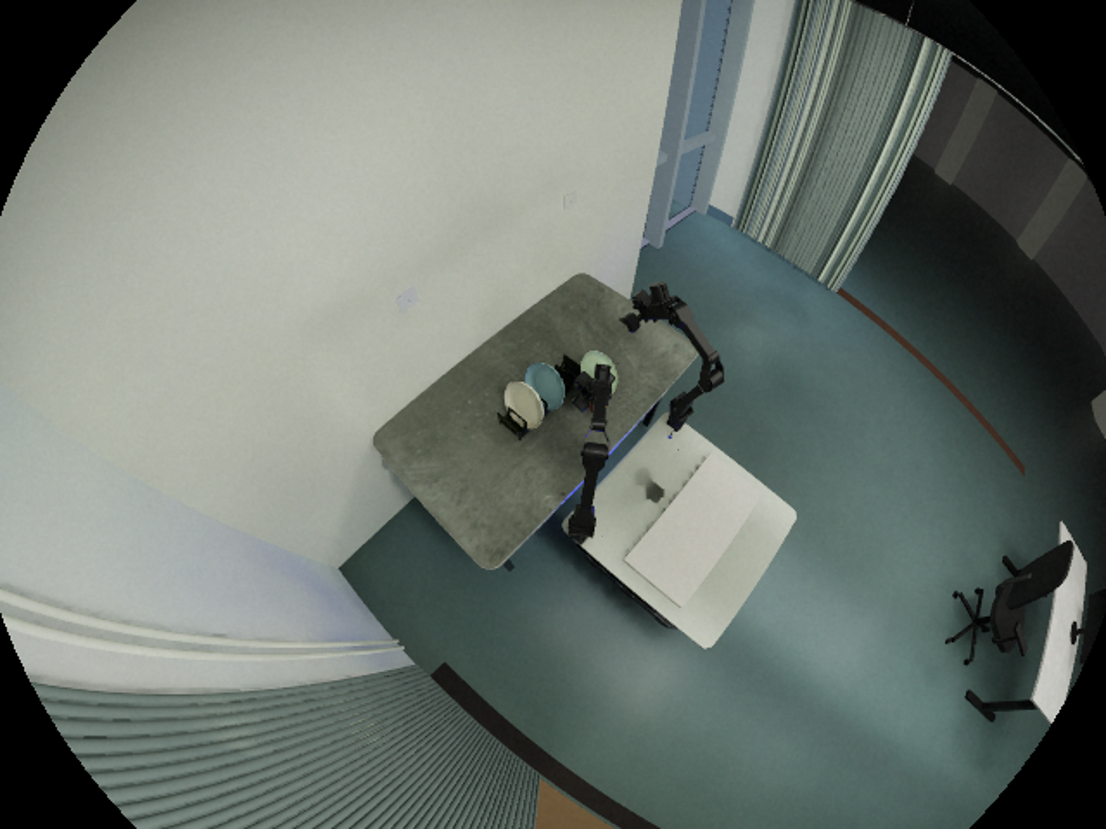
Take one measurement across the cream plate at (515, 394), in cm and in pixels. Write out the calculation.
True size: about 20.1 cm
Opposite edges: (512, 381), (535, 427)
Apparent size = sqrt((535 - 512)^2 + (427 - 381)^2) = 51 px
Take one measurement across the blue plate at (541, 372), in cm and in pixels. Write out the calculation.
True size: about 19.9 cm
Opposite edges: (530, 364), (563, 402)
Apparent size = sqrt((563 - 530)^2 + (402 - 364)^2) = 50 px
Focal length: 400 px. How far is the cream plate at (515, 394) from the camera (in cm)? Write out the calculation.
Distance = focal length * true size / apparent size = 400 * 20.1 / 51 = 157.6 cm
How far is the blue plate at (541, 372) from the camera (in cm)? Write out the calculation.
Distance = focal length * true size / apparent size = 400 * 19.9 / 50 = 159.2 cm
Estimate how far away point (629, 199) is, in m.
1.959
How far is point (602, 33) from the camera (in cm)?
101.0
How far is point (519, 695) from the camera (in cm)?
171.2
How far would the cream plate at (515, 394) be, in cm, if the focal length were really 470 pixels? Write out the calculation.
Distance = focal length * true size / apparent size = 470 * 20.1 / 51 = 185.2 cm
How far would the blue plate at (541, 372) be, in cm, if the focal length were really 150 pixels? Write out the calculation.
Distance = focal length * true size / apparent size = 150 * 19.9 / 50 = 59.7 cm
